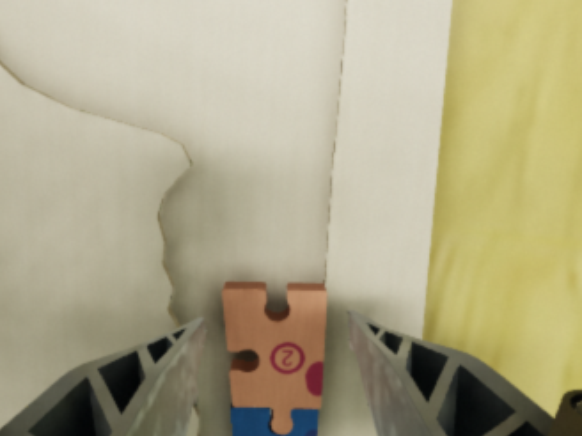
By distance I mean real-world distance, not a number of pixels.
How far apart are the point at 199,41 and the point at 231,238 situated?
0.056m

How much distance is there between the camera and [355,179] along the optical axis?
0.422 feet

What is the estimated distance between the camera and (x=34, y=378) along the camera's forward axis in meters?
0.141

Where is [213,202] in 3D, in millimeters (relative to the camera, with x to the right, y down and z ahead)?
(-22, -5, 132)

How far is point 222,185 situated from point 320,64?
0.043 m

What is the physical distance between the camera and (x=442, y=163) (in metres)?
0.134

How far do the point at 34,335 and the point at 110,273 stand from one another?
1.21 inches

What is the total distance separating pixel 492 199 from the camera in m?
0.137

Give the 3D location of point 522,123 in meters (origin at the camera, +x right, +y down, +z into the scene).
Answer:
(0.068, -0.028, 0.132)

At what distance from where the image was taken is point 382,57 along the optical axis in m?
0.121

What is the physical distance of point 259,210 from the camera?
0.133 meters

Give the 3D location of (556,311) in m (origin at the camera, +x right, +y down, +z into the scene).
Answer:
(0.085, 0.030, 0.146)

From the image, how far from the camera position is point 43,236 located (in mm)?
130

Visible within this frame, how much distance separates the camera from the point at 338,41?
0.122 m

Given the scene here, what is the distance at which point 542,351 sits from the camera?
0.150 meters
